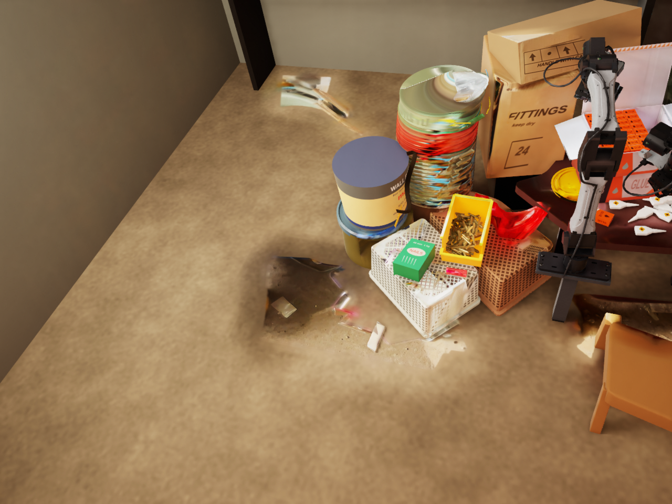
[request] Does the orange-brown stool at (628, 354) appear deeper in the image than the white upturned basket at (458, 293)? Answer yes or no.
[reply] No
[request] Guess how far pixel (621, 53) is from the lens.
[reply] 1.70 m
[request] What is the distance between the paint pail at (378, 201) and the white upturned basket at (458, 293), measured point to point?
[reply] 0.40 m
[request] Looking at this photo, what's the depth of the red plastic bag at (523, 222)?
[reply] 1.89 m
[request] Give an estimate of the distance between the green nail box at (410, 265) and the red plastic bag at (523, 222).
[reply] 0.42 m
